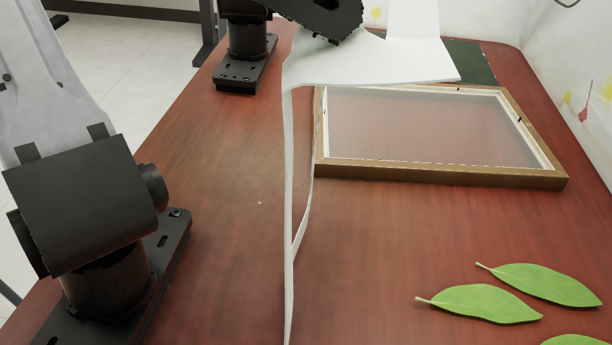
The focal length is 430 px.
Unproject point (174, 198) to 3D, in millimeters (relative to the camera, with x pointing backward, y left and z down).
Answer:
(-487, 147, 29)

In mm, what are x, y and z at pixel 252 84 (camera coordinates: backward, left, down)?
(-659, 81, -134)

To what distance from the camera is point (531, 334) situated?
377 mm

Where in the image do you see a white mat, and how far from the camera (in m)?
(328, 66), 0.185 m

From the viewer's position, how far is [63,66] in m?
0.268

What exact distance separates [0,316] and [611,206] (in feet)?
4.577

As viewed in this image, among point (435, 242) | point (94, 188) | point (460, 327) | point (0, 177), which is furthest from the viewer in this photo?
point (0, 177)

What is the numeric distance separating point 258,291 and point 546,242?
313 mm

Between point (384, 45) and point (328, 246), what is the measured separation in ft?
0.940

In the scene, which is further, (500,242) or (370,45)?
(500,242)

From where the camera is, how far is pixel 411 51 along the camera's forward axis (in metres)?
0.190

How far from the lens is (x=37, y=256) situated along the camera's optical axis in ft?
0.846

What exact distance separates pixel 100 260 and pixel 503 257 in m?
0.375

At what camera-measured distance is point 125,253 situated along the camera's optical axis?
31.6cm

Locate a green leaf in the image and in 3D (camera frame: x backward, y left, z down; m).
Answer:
(498, 306), at (-0.396, -0.177, 0.123)

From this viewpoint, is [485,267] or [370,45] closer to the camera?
[370,45]

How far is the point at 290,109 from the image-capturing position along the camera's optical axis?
20.7 centimetres

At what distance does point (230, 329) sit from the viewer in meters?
0.368

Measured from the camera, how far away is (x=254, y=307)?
385 millimetres
